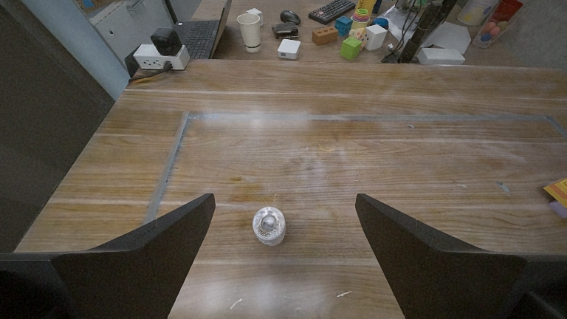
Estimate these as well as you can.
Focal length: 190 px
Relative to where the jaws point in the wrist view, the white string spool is 11.9 cm down.
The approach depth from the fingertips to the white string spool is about 13.4 cm.
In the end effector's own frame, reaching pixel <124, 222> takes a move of 31.3 cm left, 18.0 cm down and 19.8 cm forward.
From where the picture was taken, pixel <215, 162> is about 43.9 cm away.
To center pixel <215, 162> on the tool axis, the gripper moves 16.1 cm left and 9.6 cm down.
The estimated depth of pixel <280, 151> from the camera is 46.0 cm.
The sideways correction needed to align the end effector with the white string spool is 2.3 cm left.
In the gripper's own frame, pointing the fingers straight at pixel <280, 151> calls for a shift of 0.7 cm left and 7.8 cm down.
